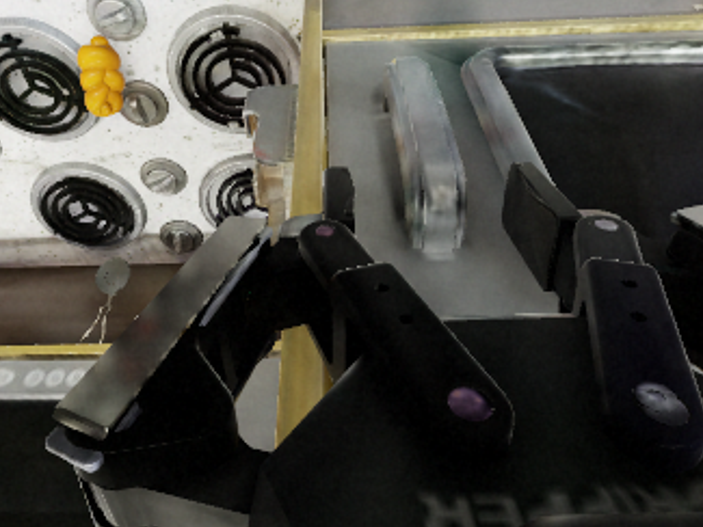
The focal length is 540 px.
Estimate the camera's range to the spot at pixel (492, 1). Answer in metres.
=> 0.351
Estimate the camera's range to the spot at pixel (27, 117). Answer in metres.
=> 0.512
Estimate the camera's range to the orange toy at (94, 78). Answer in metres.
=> 0.468
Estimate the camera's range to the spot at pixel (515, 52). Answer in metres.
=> 0.270
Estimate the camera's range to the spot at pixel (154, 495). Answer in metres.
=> 0.078
